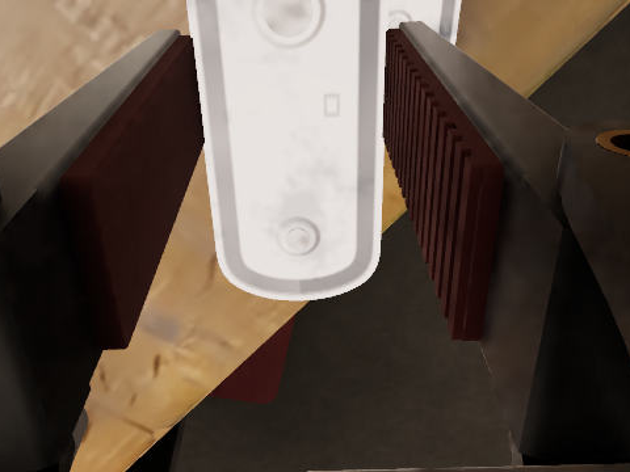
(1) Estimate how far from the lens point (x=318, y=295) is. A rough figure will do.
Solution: 15 cm.
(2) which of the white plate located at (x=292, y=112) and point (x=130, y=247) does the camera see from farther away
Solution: The white plate located at (x=292, y=112).
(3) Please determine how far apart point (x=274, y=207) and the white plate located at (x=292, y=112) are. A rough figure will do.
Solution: 2 cm.
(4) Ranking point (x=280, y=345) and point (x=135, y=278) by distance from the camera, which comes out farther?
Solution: Point (x=280, y=345).
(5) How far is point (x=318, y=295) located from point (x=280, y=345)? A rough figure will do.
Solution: 101 cm.
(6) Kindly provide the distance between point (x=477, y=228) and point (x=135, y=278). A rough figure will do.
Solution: 4 cm.
